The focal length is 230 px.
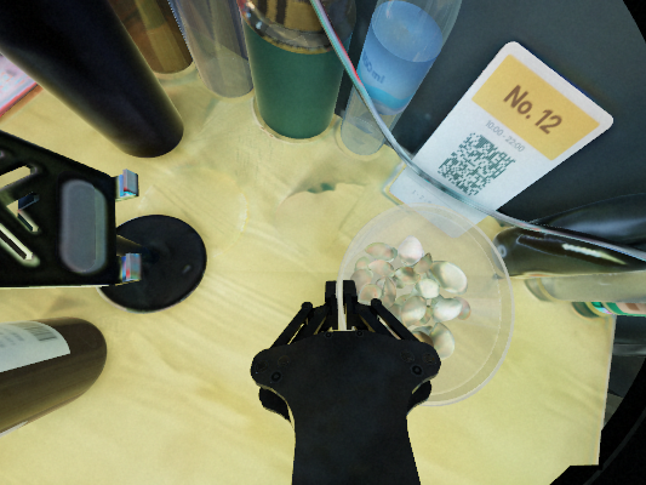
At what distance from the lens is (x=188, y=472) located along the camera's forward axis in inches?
8.63

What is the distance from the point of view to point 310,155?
297 millimetres

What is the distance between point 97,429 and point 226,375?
0.353 ft

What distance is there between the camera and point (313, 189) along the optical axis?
0.288 m

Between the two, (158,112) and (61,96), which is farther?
(158,112)

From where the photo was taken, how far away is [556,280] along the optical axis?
0.910ft

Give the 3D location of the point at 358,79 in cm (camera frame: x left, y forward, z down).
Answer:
(-3.2, 19.8, -14.1)

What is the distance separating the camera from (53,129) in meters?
0.268

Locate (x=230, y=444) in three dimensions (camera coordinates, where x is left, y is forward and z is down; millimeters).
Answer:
(83, 227, 188)

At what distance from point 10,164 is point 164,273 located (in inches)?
5.68

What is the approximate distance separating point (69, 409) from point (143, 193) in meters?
0.204

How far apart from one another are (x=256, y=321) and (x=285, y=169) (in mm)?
179

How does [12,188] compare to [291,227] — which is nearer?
[12,188]

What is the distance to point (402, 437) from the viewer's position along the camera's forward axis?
8.4 centimetres

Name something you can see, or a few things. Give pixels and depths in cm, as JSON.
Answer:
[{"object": "tumbler", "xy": [106, 58], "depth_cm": 17.6}, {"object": "green canister", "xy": [304, 98], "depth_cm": 23.6}, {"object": "black phone stand", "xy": [142, 249], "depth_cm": 21.1}]

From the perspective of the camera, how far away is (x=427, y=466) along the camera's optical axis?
0.240 meters

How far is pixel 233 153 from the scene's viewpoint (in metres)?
0.286
